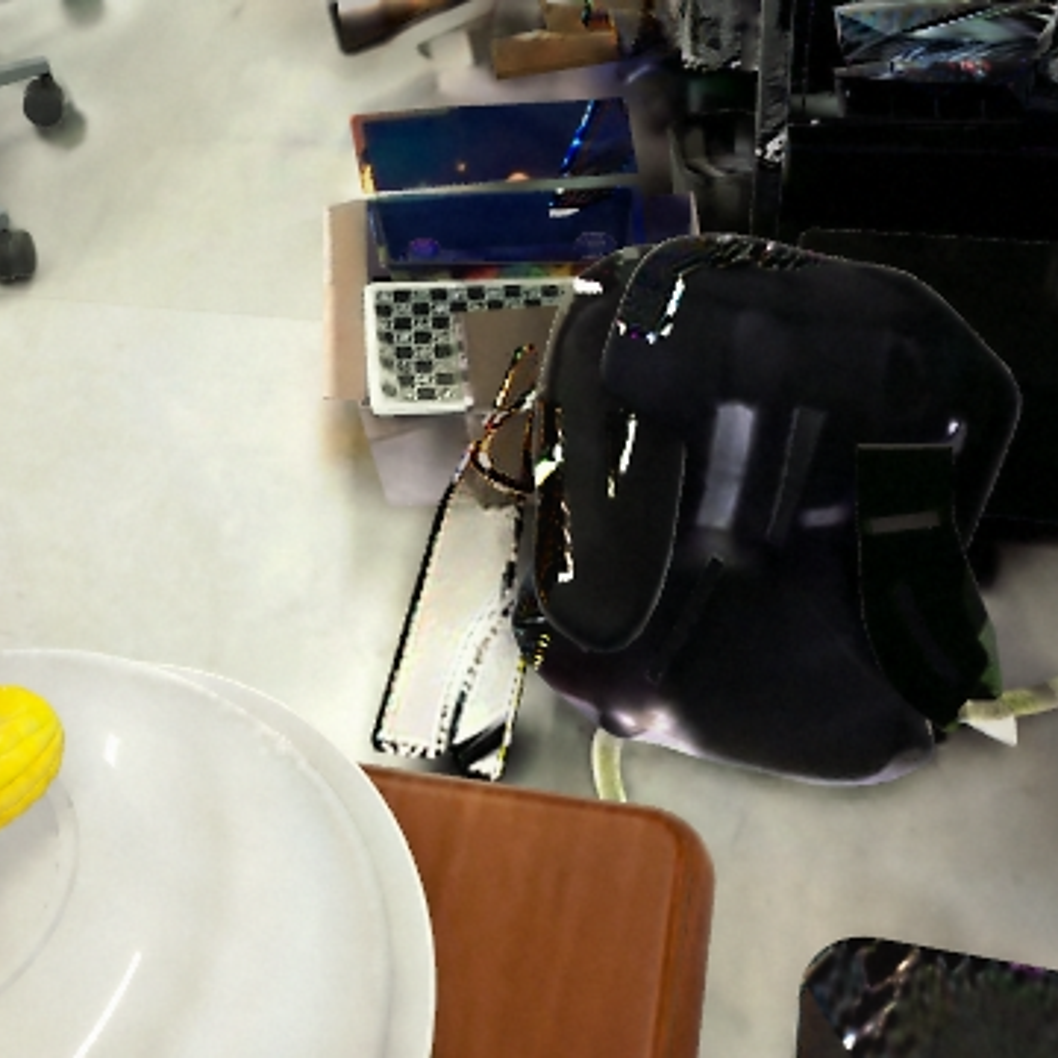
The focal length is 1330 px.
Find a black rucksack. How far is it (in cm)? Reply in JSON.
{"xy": [853, 433], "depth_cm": 102.8}
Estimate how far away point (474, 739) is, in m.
1.268
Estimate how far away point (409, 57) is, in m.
2.092
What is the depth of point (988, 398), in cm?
107.1
